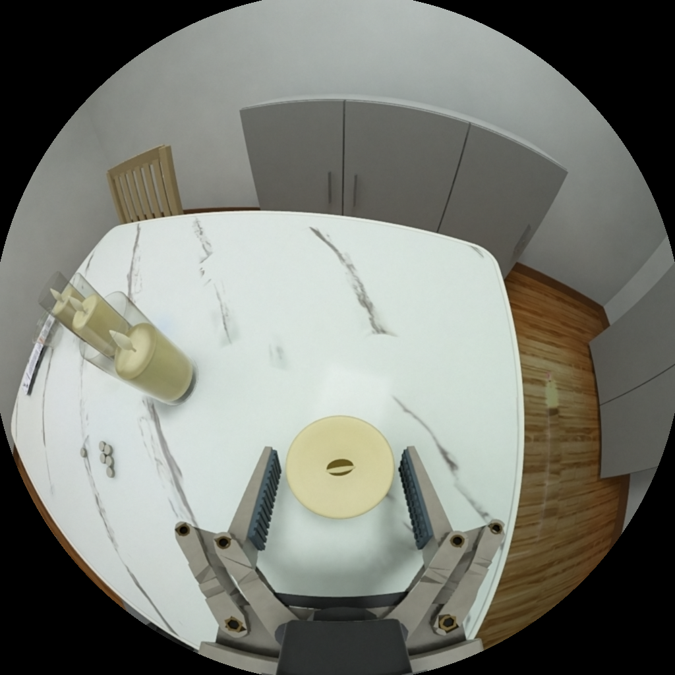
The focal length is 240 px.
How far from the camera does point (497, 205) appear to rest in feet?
2.118

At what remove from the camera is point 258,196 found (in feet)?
2.953

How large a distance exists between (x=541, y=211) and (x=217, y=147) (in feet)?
5.812

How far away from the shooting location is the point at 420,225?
33.32 inches

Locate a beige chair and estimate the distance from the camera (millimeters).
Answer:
[154,153], 455 millimeters

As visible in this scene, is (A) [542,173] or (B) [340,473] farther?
(A) [542,173]

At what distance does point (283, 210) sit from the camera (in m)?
0.952

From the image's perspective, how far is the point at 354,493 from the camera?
8.9cm

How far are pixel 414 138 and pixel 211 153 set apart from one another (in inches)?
52.81

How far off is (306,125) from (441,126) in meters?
0.447

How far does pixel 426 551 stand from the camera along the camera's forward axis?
69 mm

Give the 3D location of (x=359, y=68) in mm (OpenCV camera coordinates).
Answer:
(100, -1214, 569)

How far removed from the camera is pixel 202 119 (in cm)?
85.4

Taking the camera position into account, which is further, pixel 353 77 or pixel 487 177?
pixel 353 77

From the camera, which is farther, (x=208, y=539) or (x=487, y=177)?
(x=487, y=177)

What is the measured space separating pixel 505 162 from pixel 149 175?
123.5 centimetres

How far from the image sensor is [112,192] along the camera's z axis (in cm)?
58.3

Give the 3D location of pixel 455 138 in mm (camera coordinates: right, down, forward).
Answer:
(372, -631, 500)

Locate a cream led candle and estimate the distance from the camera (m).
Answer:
[113,348], 0.095 m
